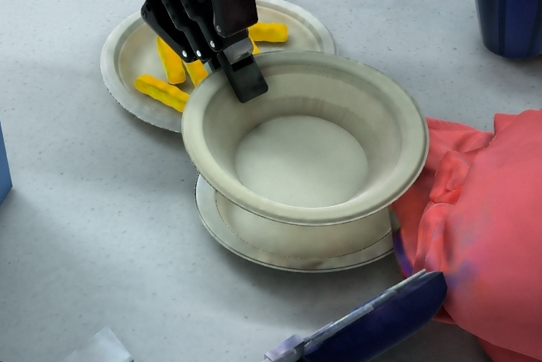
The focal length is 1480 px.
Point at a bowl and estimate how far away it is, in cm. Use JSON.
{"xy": [319, 151], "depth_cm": 99.9}
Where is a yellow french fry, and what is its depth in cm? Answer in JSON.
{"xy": [146, 87], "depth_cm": 110.4}
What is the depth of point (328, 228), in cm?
99.4
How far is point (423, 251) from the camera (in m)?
0.90
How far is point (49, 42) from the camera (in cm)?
117.4
